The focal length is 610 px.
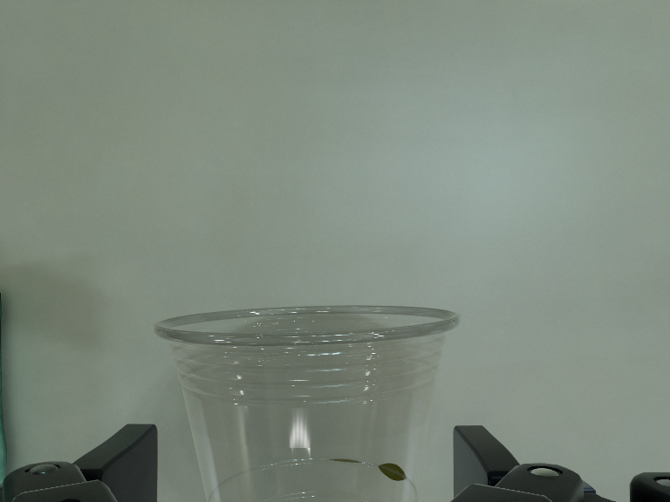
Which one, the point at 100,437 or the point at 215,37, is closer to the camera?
the point at 100,437

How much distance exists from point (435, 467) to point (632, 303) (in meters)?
0.101

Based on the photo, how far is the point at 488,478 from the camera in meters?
0.111

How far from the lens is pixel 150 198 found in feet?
0.843

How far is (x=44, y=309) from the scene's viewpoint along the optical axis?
24.5cm

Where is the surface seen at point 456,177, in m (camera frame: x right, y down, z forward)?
(0.051, -0.031, 0.256)

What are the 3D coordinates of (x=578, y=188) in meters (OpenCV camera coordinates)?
(0.102, -0.026, 0.254)

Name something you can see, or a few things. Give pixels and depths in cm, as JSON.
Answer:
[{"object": "clear cup", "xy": [254, 417], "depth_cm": 15.6}]

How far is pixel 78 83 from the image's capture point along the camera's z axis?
0.273 meters

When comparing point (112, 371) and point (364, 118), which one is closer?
point (112, 371)

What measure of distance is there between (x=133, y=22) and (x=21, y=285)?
0.424ft

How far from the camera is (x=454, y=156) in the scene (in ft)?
0.850

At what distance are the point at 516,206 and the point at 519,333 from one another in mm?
53

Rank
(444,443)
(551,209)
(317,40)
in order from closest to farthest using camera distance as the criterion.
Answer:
(444,443) → (551,209) → (317,40)

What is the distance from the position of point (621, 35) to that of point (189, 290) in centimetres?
22.1

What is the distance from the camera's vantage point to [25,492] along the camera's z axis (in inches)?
3.17

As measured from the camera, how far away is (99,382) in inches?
9.32

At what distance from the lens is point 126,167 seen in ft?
0.857
